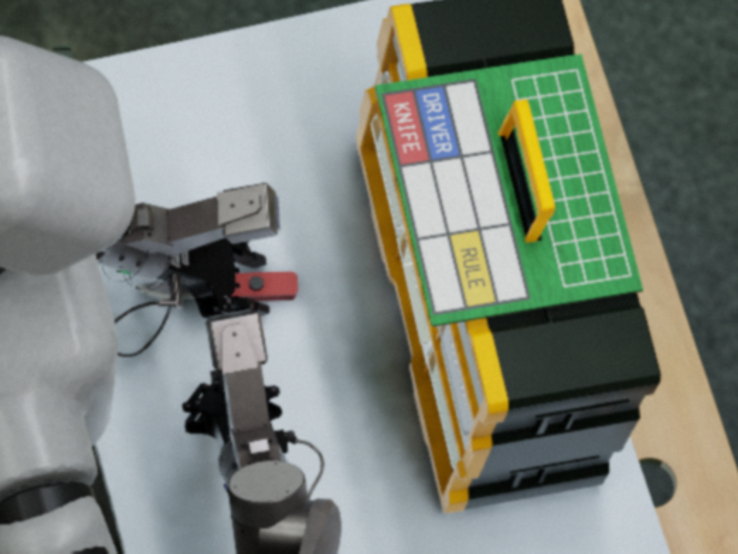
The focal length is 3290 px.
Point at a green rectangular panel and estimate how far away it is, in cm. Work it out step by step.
Location: (486, 235)
Edges: (405, 213), (610, 164)
Size in the image = √((610 − 405)² + (213 − 164)²) = 211 px
True size ≈ 19.0 cm
Distance from the camera = focal length × true size / size in the image = 3290 × 19.0 / 211 = 296.3 cm
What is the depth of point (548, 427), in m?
2.922
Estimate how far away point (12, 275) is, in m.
2.499
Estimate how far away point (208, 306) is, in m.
3.098
